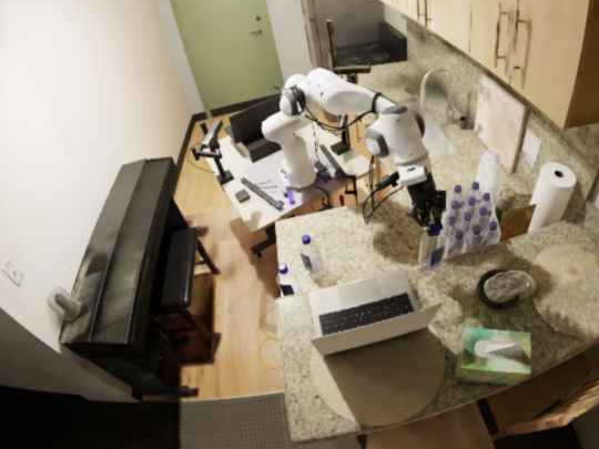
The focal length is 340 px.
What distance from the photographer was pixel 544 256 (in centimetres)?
96.2

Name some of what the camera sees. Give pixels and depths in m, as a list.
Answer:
- laptop (383,299): 1.006 m
- round woven placemat (565,294): 0.850 m
- wooden chair (511,412): 0.912 m

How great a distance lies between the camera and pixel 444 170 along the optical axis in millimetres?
1526

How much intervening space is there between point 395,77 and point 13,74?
8.047ft

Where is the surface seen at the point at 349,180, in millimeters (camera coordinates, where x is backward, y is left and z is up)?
(-1682, -249, 219)

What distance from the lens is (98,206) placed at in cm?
194.4

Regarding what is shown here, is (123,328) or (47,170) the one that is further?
(47,170)

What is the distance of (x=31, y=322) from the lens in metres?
1.201

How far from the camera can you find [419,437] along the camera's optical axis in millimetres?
956

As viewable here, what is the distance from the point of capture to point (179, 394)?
1866 millimetres

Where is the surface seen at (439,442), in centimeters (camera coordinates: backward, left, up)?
(-92.3, -43.7, -74.1)

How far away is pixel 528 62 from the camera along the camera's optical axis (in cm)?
74.7

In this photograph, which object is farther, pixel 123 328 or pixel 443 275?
pixel 123 328

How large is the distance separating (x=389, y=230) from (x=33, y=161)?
1752mm

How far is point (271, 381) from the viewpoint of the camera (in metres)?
1.860

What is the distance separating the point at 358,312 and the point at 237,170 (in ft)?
3.931

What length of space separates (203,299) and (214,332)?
0.925 feet

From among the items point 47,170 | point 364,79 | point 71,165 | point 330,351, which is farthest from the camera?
point 364,79
